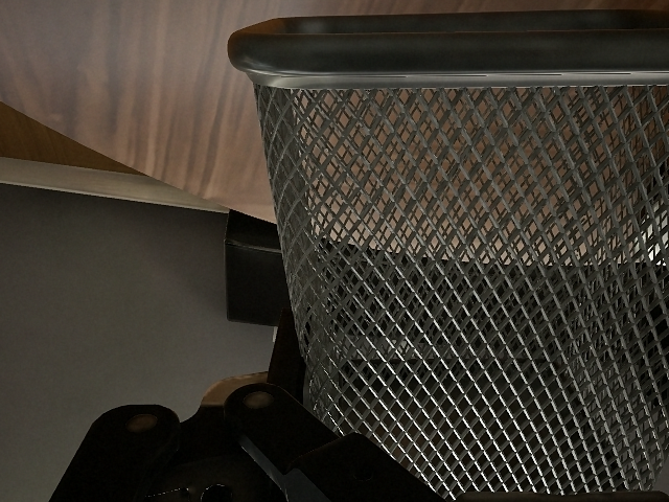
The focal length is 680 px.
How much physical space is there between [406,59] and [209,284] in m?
1.828

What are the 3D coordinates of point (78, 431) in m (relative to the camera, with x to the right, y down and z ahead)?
(-0.620, 0.438, 1.648)

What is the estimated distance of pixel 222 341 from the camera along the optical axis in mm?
1809

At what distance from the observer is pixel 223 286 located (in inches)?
74.36

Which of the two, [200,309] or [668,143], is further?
[200,309]

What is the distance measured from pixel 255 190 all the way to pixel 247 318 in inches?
59.12

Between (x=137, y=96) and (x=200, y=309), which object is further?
(x=200, y=309)

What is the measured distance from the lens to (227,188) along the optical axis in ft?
1.017

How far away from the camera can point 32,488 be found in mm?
1572

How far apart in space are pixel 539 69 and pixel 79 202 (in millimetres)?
2014

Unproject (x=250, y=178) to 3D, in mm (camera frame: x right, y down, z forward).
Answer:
(-37, -32, 302)

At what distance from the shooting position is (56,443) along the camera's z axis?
1.627 metres

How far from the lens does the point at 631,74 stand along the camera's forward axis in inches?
3.90

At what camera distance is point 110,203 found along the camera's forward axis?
1969 millimetres

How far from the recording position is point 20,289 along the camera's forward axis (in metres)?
1.805

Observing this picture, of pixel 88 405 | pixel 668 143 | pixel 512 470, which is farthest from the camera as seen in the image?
pixel 88 405

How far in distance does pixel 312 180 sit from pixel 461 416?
0.184ft
